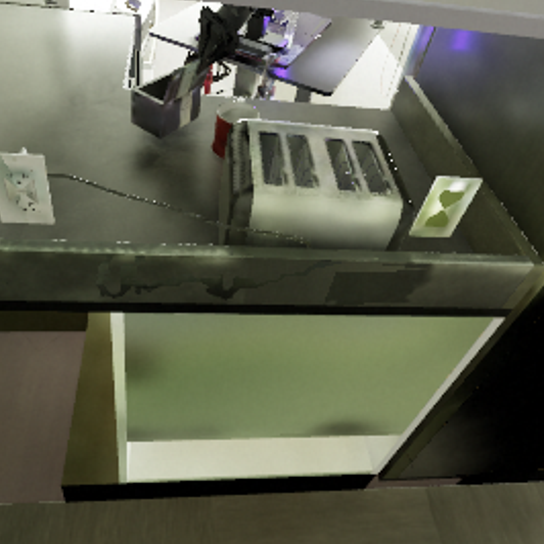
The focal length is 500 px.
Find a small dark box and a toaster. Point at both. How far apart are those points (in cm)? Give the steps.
Small dark box: pixel (160, 113), depth ≈ 101.5 cm
Toaster: pixel (360, 183), depth ≈ 75.3 cm
Offset across the image ≈ 37.5 cm
Depth offset = 101.5 - 75.3 = 26.2 cm
Total distance = √(offset across the image² + depth offset²) = √(37.5² + 26.2²) = 45.7 cm
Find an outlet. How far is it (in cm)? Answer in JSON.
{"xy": [13, 180], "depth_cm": 59.5}
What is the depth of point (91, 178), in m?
0.96
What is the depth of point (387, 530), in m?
1.36
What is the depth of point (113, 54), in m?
1.36
